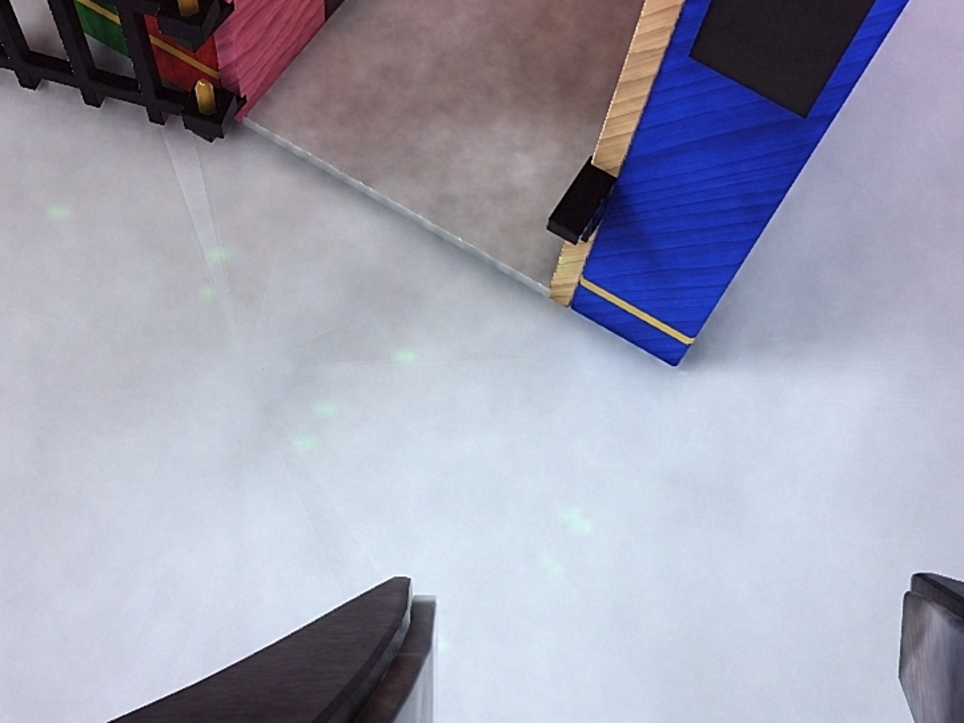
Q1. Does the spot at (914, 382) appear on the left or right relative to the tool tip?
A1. right

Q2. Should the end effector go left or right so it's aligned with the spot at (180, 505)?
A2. left

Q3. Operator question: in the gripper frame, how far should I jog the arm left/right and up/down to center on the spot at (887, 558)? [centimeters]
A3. right 7.4 cm; down 5.8 cm

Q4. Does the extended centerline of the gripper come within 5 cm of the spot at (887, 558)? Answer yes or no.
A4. no

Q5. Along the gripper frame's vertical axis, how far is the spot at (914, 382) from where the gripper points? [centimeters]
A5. down 2.3 cm

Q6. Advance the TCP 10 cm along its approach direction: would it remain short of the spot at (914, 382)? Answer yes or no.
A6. yes

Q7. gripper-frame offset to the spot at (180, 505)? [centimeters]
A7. left 8.4 cm; down 4.1 cm; forward 15.6 cm

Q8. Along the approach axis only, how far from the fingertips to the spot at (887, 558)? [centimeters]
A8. 16.9 cm

